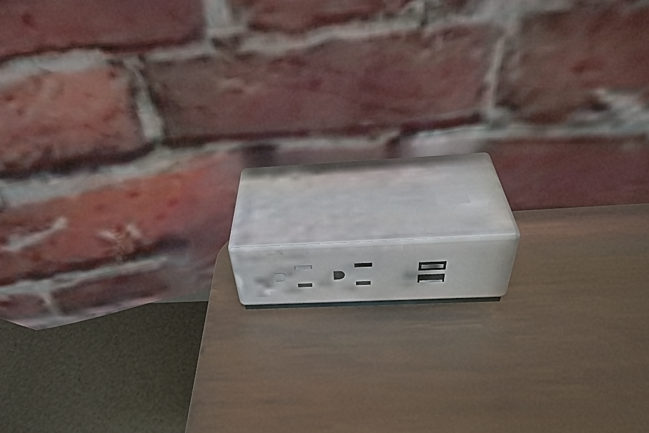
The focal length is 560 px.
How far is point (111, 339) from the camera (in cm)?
145.1
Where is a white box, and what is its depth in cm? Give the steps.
Pixel: (311, 240)
Opposite edges: (230, 235), (517, 226)
Span in pixels = √((517 − 230)² + (235 − 226)²) = 287 px
True span ≈ 13.8 cm
Depth = focal length × true span ÷ span in pixels = 560 × 13.8 ÷ 287 = 26.9 cm
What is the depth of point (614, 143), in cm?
30.5
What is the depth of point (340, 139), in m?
0.316
